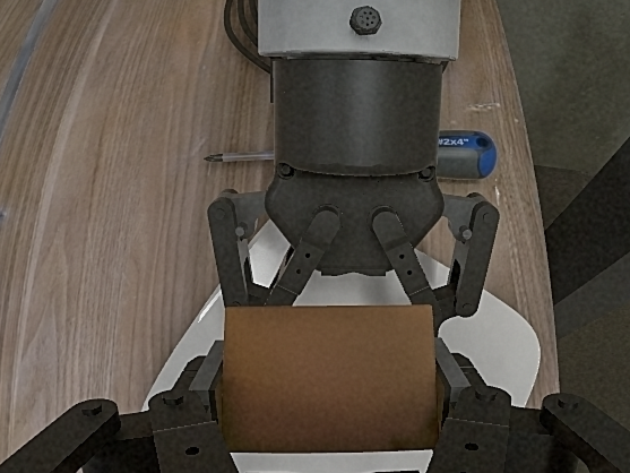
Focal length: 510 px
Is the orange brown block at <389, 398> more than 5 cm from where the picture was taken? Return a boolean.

True

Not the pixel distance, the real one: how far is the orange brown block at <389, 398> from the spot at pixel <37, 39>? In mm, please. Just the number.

528

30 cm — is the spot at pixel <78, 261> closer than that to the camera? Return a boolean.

False

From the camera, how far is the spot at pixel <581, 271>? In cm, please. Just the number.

71.0

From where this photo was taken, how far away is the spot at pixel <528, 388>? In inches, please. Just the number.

11.4

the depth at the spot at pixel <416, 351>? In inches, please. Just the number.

4.9

